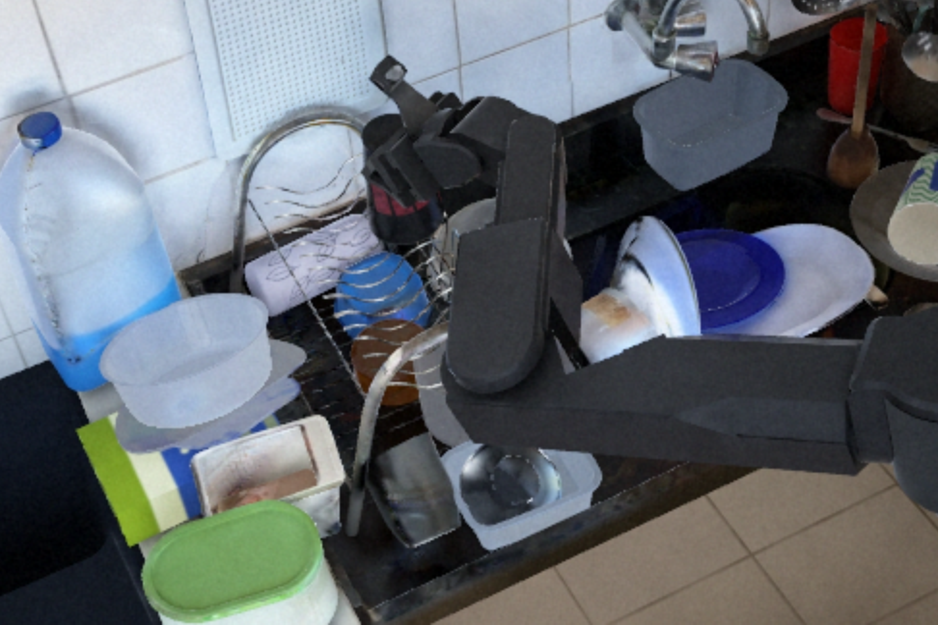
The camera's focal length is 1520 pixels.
* **more distant of the grey plastic container at x=722, y=108 / the translucent jug at x=116, y=271:** The grey plastic container.
* **the clear plastic bowl at x=215, y=357 breadth:** 17 centimeters.
* **estimated depth of the white cutting board:** 168 centimeters.
